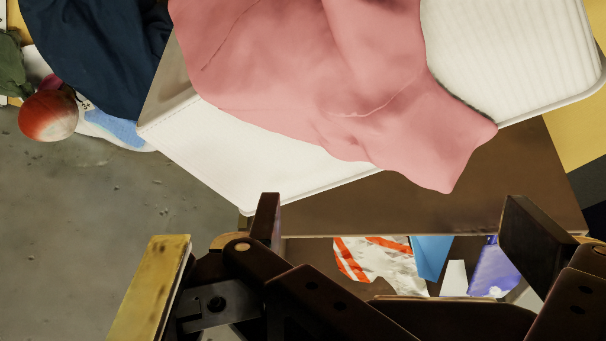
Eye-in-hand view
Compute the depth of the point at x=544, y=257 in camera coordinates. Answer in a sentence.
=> From the lens, the point at x=544, y=257 is about 13.0 cm away.
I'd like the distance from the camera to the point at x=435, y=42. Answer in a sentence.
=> The distance between the camera and the point at x=435, y=42 comes out to 28.3 cm.
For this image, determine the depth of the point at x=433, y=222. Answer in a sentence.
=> Measured from the camera, the point at x=433, y=222 is 56.5 cm away.
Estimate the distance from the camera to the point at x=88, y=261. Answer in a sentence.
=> From the viewpoint of this photo, the point at x=88, y=261 is 70.2 cm away.
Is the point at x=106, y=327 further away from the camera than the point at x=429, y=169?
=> Yes.
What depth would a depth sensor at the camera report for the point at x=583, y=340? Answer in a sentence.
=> Along the camera's viewing axis, the point at x=583, y=340 is 7.8 cm out.
